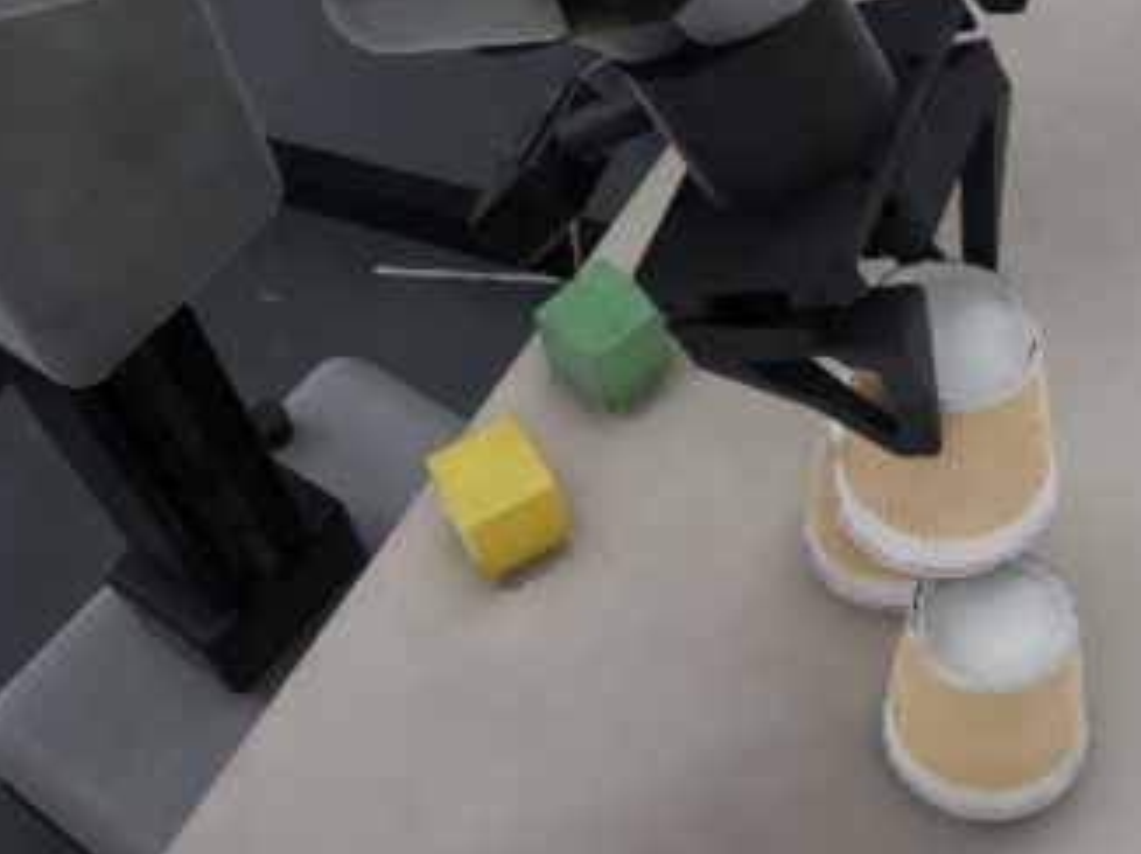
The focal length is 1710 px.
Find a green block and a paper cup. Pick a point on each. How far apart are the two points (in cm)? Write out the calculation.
Green block: pixel (593, 355), depth ≈ 67.4 cm
Paper cup: pixel (1020, 670), depth ≈ 53.1 cm
Difference in the image plane ≈ 17.1 cm
Depth difference = 67.4 - 53.1 = 14.3 cm
Total distance = sqrt(difference in the image plane^2 + depth difference^2) = sqrt(17.1^2 + 14.3^2) = 22.3 cm
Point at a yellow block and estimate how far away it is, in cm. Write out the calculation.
Position in the image: (477, 477)
Opposite edges: (469, 434), (529, 555)
Size in pixels = sqrt((529 - 469)^2 + (555 - 434)^2) = 135 px
Real size ≈ 5.3 cm
Depth = focal length * real size / size in pixels = 1710 * 5.3 / 135 = 67.1 cm
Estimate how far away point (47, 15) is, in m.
0.75
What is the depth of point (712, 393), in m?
0.70
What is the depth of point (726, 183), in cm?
43.3
